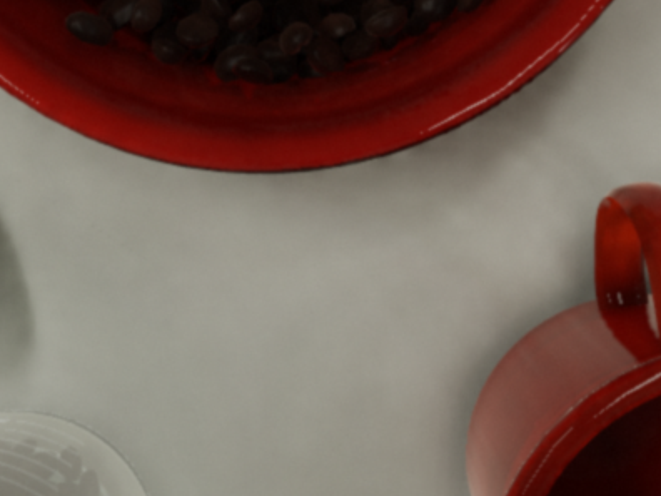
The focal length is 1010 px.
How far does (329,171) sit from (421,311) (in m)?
0.041

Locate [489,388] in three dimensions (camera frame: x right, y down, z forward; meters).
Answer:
(0.038, 0.033, 0.240)

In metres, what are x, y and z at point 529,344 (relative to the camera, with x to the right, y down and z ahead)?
(0.047, 0.023, 0.236)

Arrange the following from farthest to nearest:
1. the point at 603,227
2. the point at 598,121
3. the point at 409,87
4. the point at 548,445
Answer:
the point at 598,121, the point at 603,227, the point at 409,87, the point at 548,445

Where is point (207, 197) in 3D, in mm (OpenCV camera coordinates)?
(-30, -12, 246)

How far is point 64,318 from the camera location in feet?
0.822

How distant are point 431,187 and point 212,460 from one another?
8.8 cm

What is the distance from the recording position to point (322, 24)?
0.213 meters

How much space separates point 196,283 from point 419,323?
5.6cm

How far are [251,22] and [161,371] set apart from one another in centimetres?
9.1

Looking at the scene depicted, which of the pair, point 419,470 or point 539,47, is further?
point 419,470

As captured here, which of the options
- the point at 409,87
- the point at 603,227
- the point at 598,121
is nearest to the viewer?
the point at 409,87

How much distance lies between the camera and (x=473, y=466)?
0.235 metres

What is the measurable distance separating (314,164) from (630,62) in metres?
0.094

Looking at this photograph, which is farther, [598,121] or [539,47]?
[598,121]

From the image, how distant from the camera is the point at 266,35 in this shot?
0.234 metres

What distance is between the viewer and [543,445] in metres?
0.172

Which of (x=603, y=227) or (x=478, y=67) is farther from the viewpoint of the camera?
(x=603, y=227)

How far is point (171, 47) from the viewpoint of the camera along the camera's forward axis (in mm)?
211

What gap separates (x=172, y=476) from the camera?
25.6 cm

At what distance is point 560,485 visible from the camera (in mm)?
252

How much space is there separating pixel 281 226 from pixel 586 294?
7.7cm

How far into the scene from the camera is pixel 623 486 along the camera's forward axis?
251 mm
